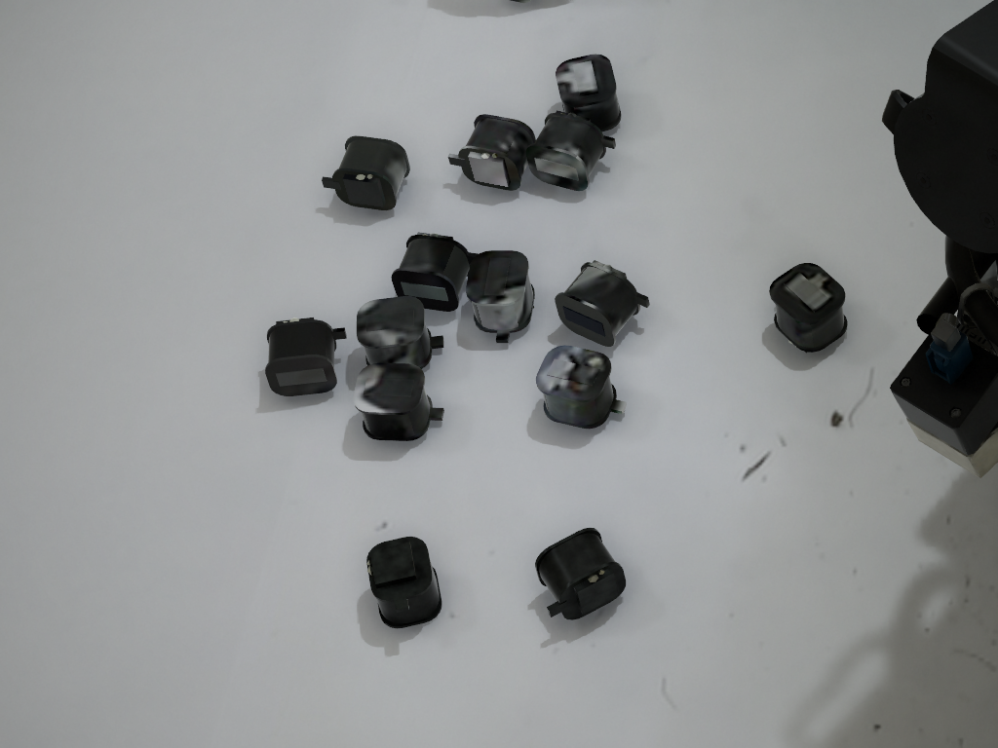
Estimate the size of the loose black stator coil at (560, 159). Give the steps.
Real span ≈ 3.5 cm
Opposite edges: (545, 182), (590, 118)
Span in the image = √((590 - 545)² + (182 - 118)²) = 78 px
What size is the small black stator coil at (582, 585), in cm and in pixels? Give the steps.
Real span ≈ 3.0 cm
Opposite edges: (559, 541), (595, 609)
Span in the image = √((595 - 559)² + (609 - 541)²) = 77 px
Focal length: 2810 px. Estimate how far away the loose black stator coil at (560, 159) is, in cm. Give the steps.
Depth = focal length × real span / span in the image = 2810 × 3.5 / 78 = 126.1 cm
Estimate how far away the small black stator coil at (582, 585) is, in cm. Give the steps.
Depth = focal length × real span / span in the image = 2810 × 3.0 / 77 = 109.5 cm
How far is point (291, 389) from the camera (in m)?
1.176
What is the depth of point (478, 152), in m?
1.215
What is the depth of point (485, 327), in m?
1.180
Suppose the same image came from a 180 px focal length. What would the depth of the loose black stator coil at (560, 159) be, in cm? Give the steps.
Depth = focal length × real span / span in the image = 180 × 3.5 / 78 = 8.1 cm
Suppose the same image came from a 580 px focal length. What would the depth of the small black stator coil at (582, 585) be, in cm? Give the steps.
Depth = focal length × real span / span in the image = 580 × 3.0 / 77 = 22.6 cm
